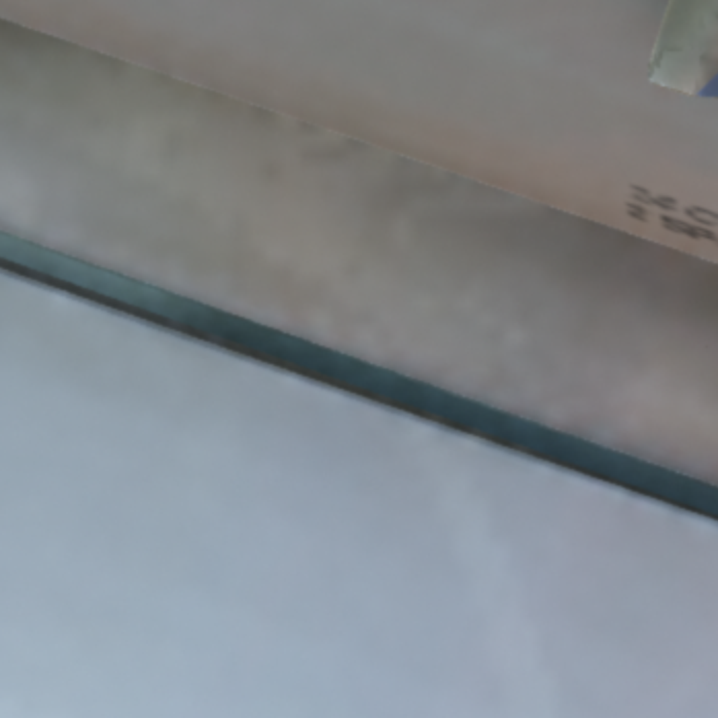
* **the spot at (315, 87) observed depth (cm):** 36
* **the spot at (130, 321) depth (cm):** 40
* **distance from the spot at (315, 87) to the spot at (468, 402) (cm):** 6
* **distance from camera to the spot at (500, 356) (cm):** 38
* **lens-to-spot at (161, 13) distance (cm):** 36
